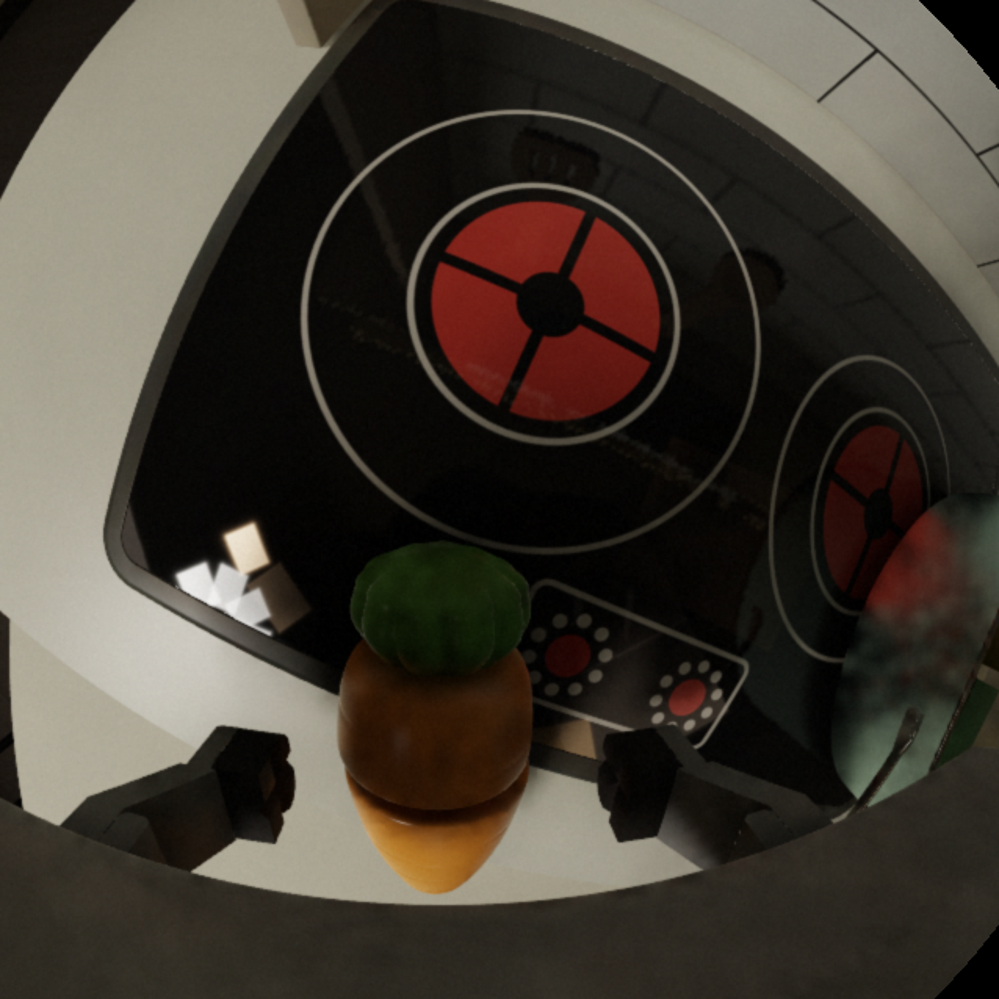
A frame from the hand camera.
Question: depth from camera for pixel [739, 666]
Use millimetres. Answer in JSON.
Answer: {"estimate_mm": 104}

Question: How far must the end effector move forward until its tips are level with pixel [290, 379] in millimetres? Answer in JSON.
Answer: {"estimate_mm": 18}

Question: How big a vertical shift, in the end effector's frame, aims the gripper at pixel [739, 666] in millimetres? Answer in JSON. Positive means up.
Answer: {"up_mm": 9}

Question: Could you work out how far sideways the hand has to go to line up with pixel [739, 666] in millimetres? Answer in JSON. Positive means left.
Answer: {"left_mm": -77}

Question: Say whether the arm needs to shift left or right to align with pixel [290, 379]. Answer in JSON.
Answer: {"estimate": "left"}

